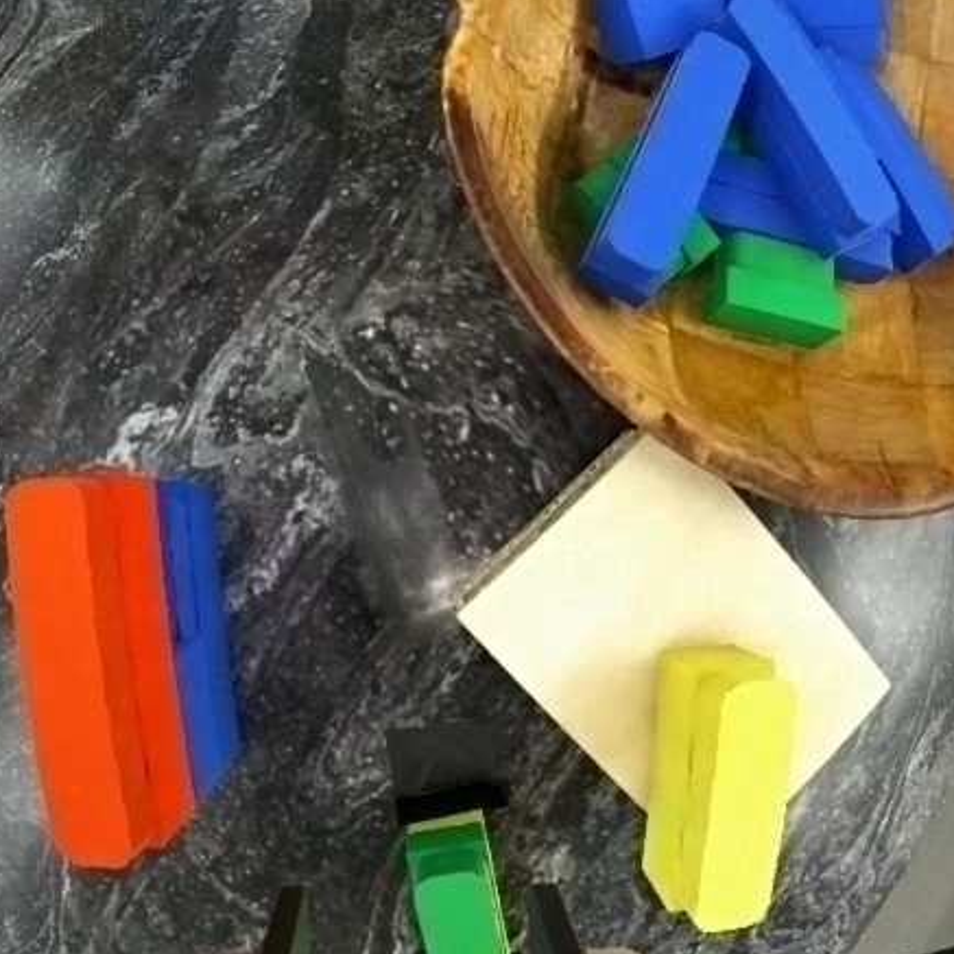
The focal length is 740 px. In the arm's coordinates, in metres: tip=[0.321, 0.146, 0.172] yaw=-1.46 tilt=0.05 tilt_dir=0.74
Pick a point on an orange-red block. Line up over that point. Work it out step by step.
Orange-red block: pixel (101, 645)
Going straight down, the gripper lands at: (423, 730)
Gap right in the picture ≈ -0.094 m
Gap up in the picture ≈ 0.060 m
Picture right, in the arm's axes = (cos(yaw), sin(yaw)) = (cos(-1.46), sin(-1.46)) = (0.111, -0.994)
Picture up, in the arm's axes = (-sin(yaw), cos(yaw)) = (0.994, 0.111)
Move = gap right × picture right + gap up × picture up = -0.094 × (0.111, -0.994) + 0.060 × (0.994, 0.111) = (0.049, 0.100) m
New position = tip + move = (0.321, 0.146) + (0.049, 0.100) = (0.370, 0.246) m
Length of the move = √(0.049² + 0.100²) = 0.111 m
Lined up before moving (within 0.02 m)? 0.111 ≥ 0.02, so no
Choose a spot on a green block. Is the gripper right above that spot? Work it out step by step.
Green block: pixel (782, 304)
Going straight down, the gripper lands at: (423, 730)
Gap right in the picture ≈ 0.164 m
Gap up in the picture ≈ 0.189 m
Picture right, in the arm's axes = (cos(yaw), sin(yaw)) = (cos(-1.46), sin(-1.46)) = (0.111, -0.994)
Picture up, in the arm's axes = (-sin(yaw), cos(yaw)) = (0.994, 0.111)
Move = gap right × picture right + gap up × picture up = 0.164 × (0.111, -0.994) + 0.189 × (0.994, 0.111) = (0.206, -0.142) m
New position = tip + move = (0.321, 0.146) + (0.206, -0.142) = (0.527, 0.004) m
Length of the move = √(0.206² + (-0.142)²) = 0.250 m
Lined up (within 0.02 m)? 0.250 ≥ 0.02, so no
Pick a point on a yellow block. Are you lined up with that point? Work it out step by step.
Yellow block: pixel (704, 789)
Going straight down, the gripper lands at: (423, 730)
Gap right in the picture ≈ 0.091 m
Gap up in the picture ≈ 0.007 m (as if seen from straight overhead; perspective puts the point's pixel below the landing spot)
Picture right, in the arm's axes = (cos(yaw), sin(yaw)) = (cos(-1.46), sin(-1.46)) = (0.111, -0.994)
Picture up, in the arm's axes = (-sin(yaw), cos(yaw)) = (0.994, 0.111)
Move = gap right × picture right + gap up × picture up = 0.091 × (0.111, -0.994) + 0.007 × (0.994, 0.111) = (0.017, -0.090) m
New position = tip + move = (0.321, 0.146) + (0.017, -0.090) = (0.338, 0.056) m
Length of the move = √(0.017² + (-0.090)²) = 0.092 m
Lined up (within 0.02 m)? 0.092 ≥ 0.02, so no
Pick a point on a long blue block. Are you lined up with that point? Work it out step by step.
Long blue block: pixel (837, 153)
Going straight down, the gripper lands at: (423, 730)
Gap right in the picture ≈ 0.184 m
Gap up in the picture ≈ 0.248 m
Picture right, in the arm's axes = (cos(yaw), sin(yaw)) = (cos(-1.46), sin(-1.46)) = (0.111, -0.994)
Picture up, in the arm's axes = (-sin(yaw), cos(yaw)) = (0.994, 0.111)
Move = gap right × picture right + gap up × picture up = 0.184 × (0.111, -0.994) + 0.248 × (0.994, 0.111) = (0.267, -0.155) m
New position = tip + move = (0.321, 0.146) + (0.267, -0.155) = (0.588, -0.009) m
Length of the move = √(0.267² + (-0.155)²) = 0.309 m
Lined up (within 0.02 m)? 0.309 ≥ 0.02, so no
